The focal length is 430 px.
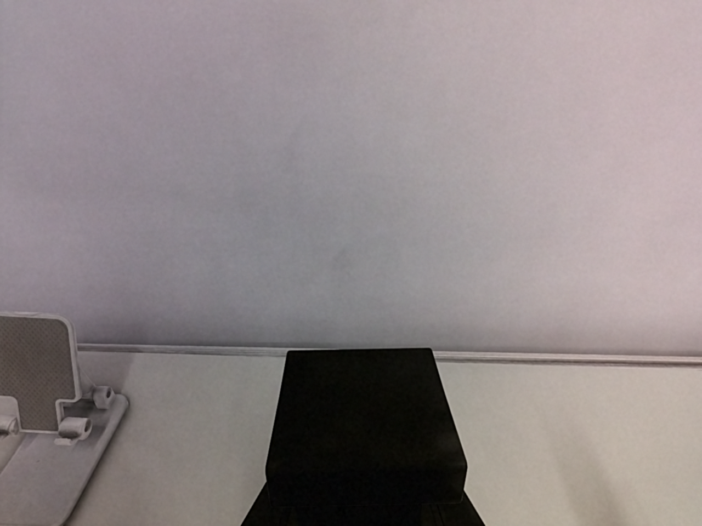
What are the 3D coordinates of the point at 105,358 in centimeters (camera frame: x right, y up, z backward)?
(-24.6, -9.5, -42.7)

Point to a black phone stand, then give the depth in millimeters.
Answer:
(358,461), 53 millimeters

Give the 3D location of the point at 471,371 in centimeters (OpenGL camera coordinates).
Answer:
(12.2, -11.0, -43.1)

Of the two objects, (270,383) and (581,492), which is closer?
(581,492)

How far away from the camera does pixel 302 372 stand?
0.068 metres

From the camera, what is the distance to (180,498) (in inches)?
12.67

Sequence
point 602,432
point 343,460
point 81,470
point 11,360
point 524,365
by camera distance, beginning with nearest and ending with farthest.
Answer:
1. point 343,460
2. point 11,360
3. point 81,470
4. point 602,432
5. point 524,365

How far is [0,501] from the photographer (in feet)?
1.011

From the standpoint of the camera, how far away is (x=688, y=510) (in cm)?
32.9

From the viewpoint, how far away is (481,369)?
433mm

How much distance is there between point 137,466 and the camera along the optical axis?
1.116ft

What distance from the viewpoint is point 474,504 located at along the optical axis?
327mm

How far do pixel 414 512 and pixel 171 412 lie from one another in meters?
0.355

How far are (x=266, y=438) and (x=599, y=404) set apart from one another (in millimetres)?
311

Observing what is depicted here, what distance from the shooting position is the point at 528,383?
42.1 cm

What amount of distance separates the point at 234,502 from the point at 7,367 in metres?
0.192

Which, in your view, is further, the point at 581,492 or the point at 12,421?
the point at 581,492

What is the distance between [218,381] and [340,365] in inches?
14.75
